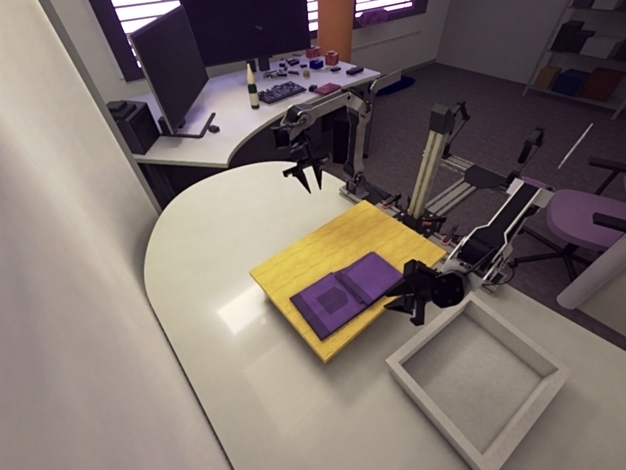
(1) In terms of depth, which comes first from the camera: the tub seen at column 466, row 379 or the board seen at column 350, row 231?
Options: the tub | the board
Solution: the tub
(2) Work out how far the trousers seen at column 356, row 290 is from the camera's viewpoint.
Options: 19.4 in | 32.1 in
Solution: 32.1 in
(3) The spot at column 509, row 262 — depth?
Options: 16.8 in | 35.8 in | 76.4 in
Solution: 76.4 in
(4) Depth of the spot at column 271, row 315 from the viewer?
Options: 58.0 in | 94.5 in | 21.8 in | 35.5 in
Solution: 35.5 in
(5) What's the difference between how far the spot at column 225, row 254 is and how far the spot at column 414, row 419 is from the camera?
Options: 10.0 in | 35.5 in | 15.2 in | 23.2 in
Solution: 15.2 in
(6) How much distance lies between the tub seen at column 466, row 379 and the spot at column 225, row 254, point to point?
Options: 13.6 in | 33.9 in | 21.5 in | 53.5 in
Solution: 33.9 in
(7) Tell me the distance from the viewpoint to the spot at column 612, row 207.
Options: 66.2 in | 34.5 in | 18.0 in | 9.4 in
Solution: 66.2 in
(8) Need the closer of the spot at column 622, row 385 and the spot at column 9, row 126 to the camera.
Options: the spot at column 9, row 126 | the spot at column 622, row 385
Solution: the spot at column 9, row 126
